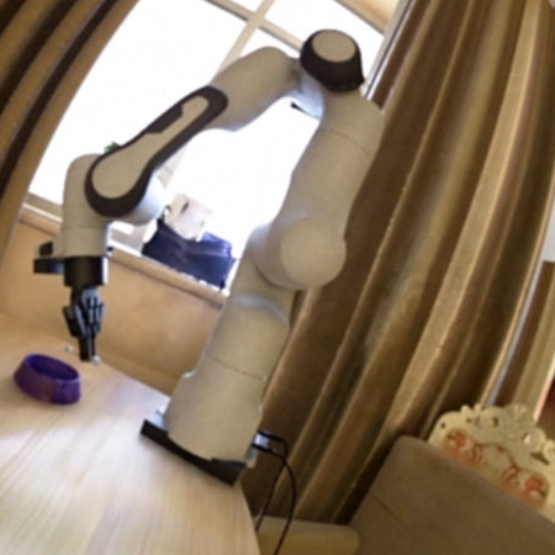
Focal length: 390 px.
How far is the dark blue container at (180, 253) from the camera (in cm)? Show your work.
Real size ~ 25.3 cm
Edges: (151, 233), (233, 268)
Size in the image = sqrt((233 - 151)**2 + (268 - 233)**2) = 89 px
Distance = focal length * real size / size in the image = 390 * 25.3 / 89 = 110.9 cm
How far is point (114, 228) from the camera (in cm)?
125.5
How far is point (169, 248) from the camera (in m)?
1.000
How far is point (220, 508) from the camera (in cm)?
47.5
